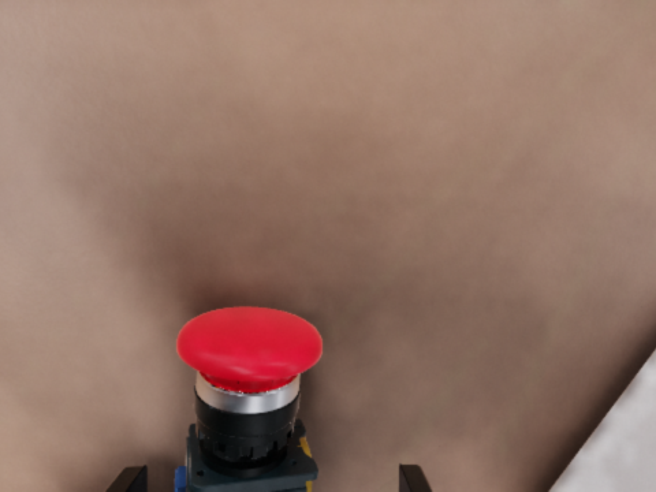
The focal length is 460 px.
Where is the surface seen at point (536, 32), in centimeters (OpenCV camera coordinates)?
(7.4, -7.6, 16.5)

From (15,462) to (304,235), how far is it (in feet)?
0.354

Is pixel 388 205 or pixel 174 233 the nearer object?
pixel 174 233

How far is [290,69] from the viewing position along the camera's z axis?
0.141m

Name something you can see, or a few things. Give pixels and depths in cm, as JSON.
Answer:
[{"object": "red push button", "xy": [253, 395], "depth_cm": 11.8}]

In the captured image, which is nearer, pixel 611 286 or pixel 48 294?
pixel 48 294

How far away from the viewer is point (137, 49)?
0.128 m

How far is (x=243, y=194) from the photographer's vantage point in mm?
143

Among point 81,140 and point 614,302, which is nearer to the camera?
point 81,140

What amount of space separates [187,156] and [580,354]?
176mm

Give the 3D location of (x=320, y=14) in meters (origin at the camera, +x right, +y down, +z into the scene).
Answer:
(-0.002, -0.070, 0.141)

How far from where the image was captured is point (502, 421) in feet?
0.623

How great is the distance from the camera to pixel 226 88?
0.448 ft

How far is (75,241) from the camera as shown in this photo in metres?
0.131

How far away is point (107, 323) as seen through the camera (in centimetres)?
13.7

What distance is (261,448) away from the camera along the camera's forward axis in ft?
0.404

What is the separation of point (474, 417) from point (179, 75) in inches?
6.42

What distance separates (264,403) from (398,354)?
2.57 inches
